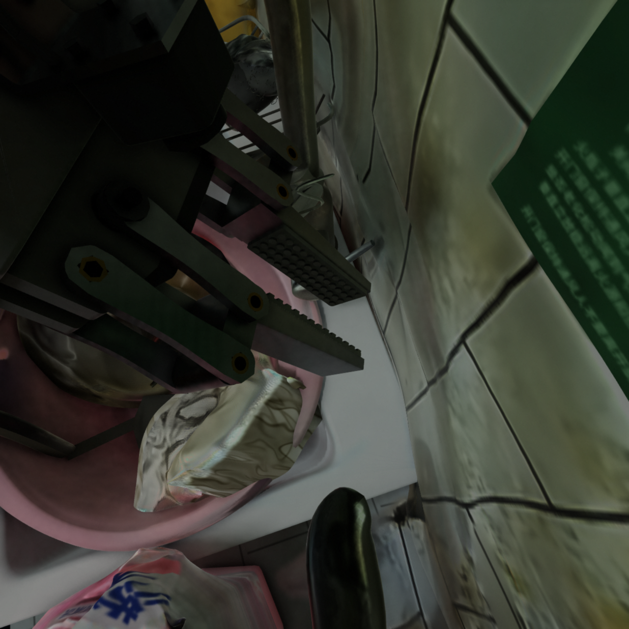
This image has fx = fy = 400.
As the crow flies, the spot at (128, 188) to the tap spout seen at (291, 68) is 16.7 centimetres.
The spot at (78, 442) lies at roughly 46.0 centimetres from the camera.
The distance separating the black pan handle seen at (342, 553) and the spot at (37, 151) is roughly 20.2 centimetres.
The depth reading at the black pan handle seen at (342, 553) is 19.6 centimetres.
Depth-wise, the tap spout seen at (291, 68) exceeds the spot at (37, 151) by 13.9 centimetres.
